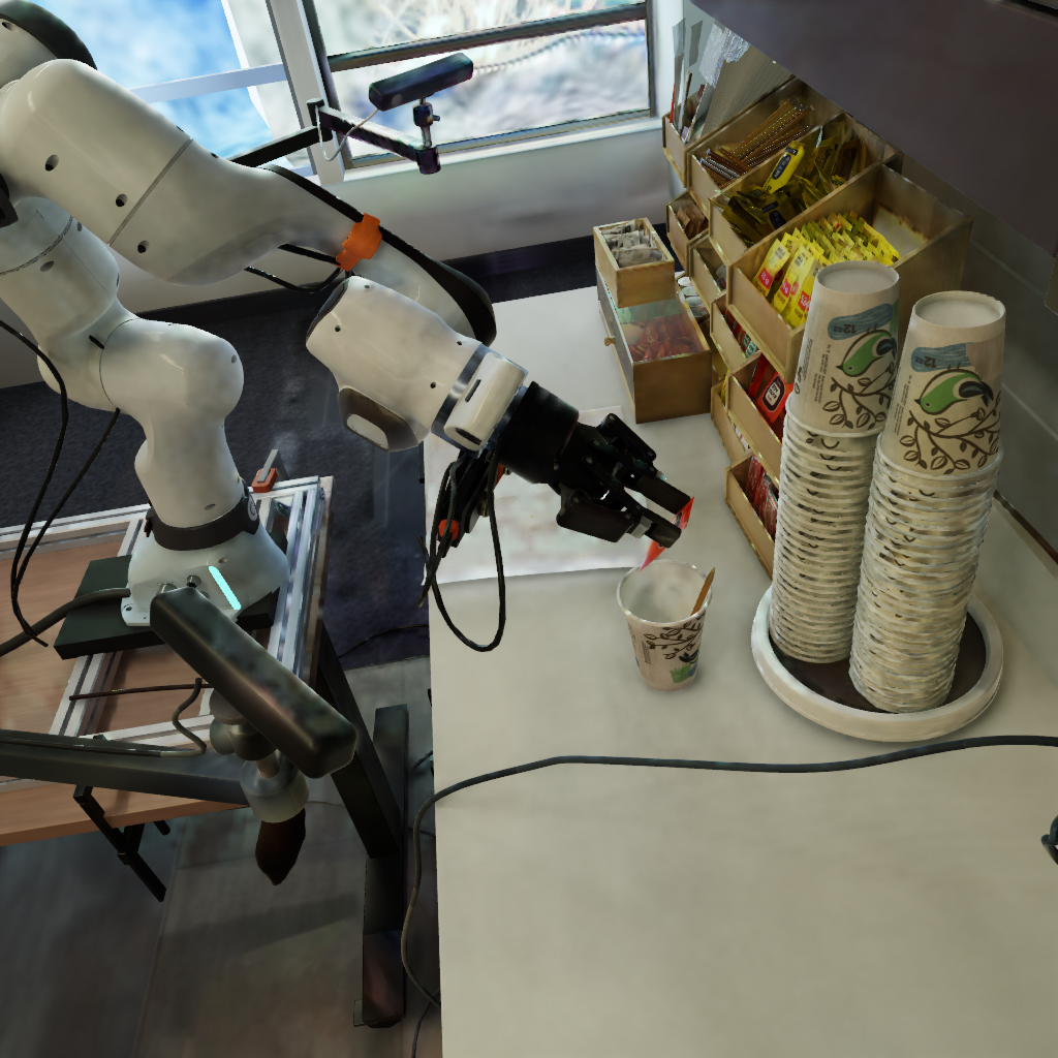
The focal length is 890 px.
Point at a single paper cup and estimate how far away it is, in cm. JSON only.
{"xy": [675, 582], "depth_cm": 88.8}
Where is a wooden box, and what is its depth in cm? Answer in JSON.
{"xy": [675, 325], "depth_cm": 127.1}
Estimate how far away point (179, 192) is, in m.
0.683
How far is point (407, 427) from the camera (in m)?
0.788
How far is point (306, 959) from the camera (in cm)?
162.6
